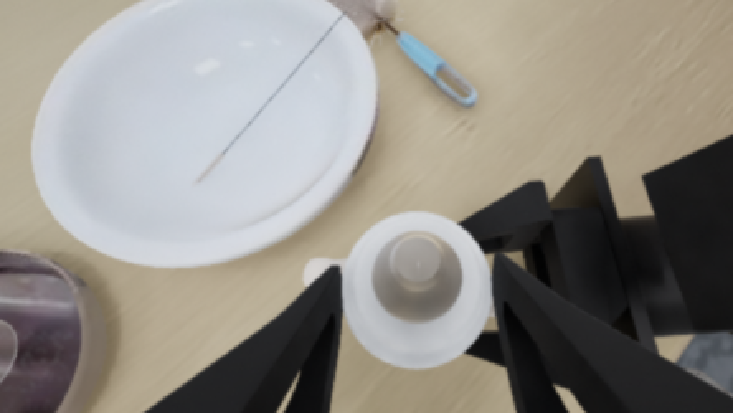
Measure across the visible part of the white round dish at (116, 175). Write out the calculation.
Physical size ≈ 19.5 cm
Edges: (46, 203), (366, 43)
Size in pixels = √((366 − 46)² + (203 − 43)²) = 358 px
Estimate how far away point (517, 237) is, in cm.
16.8
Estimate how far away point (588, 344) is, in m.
0.060
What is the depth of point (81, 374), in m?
0.182
